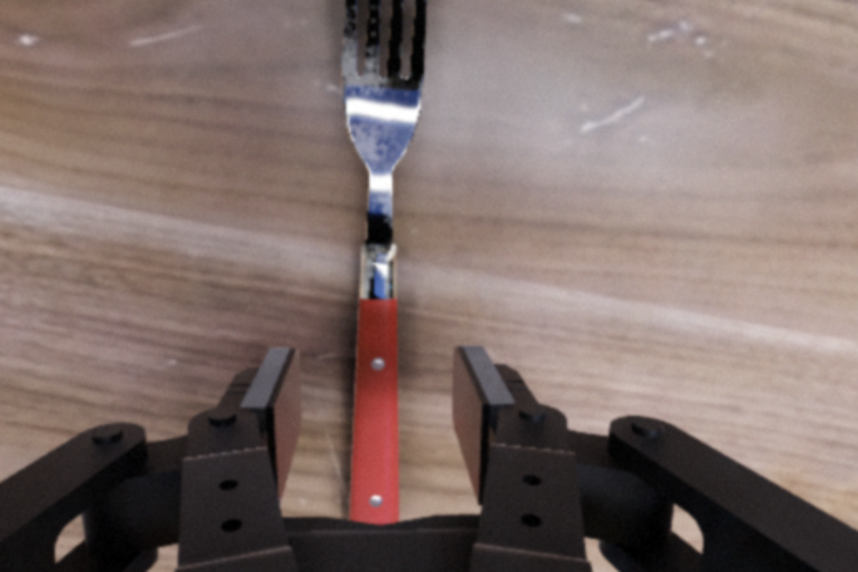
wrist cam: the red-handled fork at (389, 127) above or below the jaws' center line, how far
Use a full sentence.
Relative to where the jaws point in the wrist view, the red-handled fork is 63 mm up.

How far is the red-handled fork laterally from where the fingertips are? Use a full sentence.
I need to move sideways to line up with the red-handled fork, and the move is 5 mm right.

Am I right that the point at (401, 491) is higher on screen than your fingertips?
No.

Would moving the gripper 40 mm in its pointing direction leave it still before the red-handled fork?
Yes

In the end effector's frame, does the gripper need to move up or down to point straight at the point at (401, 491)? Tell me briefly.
The gripper should go down.

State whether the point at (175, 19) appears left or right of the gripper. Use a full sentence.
To reach the point at (175, 19), the hand has to go left.

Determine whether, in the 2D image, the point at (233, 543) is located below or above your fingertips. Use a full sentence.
The point at (233, 543) appears below the fingertips in the 2D image.

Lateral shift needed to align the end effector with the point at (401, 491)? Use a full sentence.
The lateral shift required before the jaws line up with the point at (401, 491) is 9 mm right.

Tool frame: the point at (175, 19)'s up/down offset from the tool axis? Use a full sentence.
Aligning the fingers with the point at (175, 19), as seen in the wrist camera, takes a vertical move of 94 mm up.

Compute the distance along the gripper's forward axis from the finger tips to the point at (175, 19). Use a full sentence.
Moving straight along its axis, the tool tip reaches the level of the point at (175, 19) after 54 mm.

